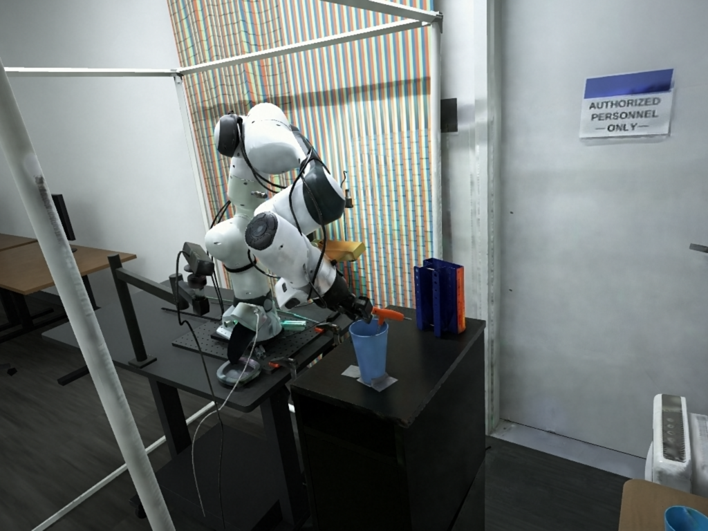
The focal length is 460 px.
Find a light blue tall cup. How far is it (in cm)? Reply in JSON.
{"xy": [366, 342], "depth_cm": 102.3}
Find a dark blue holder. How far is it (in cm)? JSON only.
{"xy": [431, 294], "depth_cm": 129.1}
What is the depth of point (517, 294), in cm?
208.9
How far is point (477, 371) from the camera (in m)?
1.32
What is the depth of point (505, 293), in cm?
211.8
